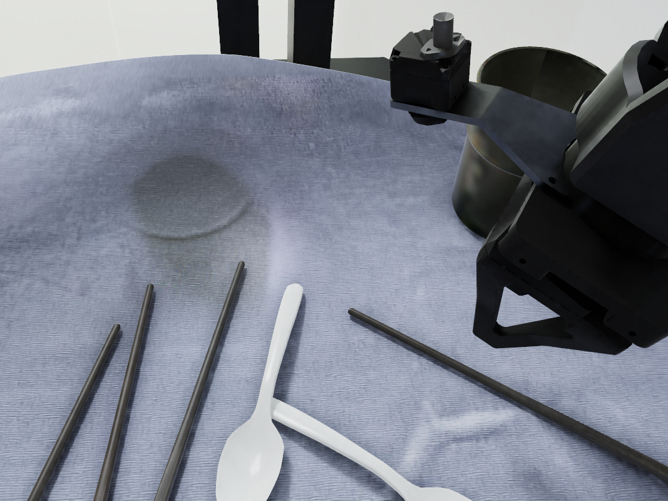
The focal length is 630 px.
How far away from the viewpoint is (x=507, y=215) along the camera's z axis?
10.07 inches

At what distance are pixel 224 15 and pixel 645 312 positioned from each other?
681mm

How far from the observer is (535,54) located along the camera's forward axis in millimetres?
415

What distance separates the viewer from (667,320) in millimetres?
217

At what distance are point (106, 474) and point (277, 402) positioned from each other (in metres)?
0.093

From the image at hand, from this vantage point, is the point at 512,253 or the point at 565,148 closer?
the point at 512,253

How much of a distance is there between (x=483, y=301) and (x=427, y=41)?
0.116 m

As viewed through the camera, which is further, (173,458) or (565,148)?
(173,458)

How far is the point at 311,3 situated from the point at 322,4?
0.014 metres

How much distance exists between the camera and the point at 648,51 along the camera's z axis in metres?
0.211

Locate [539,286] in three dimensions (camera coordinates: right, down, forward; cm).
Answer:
(7.9, 1.4, 24.4)

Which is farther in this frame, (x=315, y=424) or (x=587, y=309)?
(x=315, y=424)

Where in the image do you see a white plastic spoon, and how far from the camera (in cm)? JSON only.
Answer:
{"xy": [255, 467], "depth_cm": 32.3}

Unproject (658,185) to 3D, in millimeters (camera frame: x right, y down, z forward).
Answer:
(99, -20, 195)

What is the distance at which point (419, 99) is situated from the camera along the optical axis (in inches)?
9.88

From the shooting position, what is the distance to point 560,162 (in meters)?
0.241

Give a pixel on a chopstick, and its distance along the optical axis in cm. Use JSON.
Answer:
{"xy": [103, 481], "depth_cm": 30.9}

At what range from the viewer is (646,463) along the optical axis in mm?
336

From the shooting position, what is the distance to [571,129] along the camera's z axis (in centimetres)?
25.4
